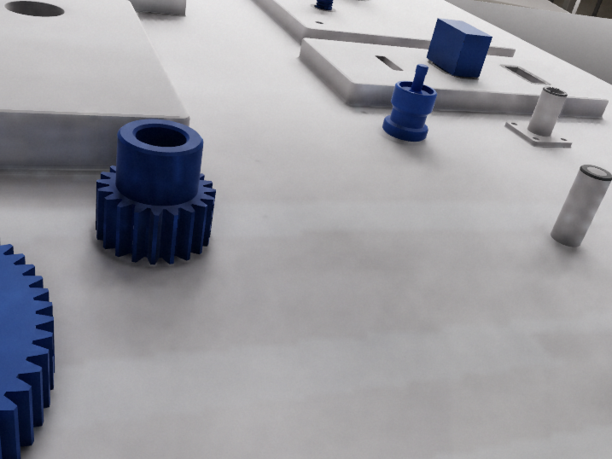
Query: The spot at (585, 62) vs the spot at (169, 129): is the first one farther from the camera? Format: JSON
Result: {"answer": true}
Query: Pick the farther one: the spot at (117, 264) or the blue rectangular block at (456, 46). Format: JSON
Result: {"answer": "blue rectangular block at (456, 46)"}
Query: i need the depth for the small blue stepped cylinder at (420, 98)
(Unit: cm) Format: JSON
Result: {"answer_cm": 19.0}
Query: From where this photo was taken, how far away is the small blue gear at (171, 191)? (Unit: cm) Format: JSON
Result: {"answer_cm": 11.5}
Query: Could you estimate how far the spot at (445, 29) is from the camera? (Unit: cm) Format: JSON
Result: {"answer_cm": 24.4}
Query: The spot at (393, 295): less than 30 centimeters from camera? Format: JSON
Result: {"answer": true}
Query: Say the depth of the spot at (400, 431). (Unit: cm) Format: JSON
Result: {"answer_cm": 9.5}
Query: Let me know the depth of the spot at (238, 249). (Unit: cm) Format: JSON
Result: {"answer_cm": 12.8}
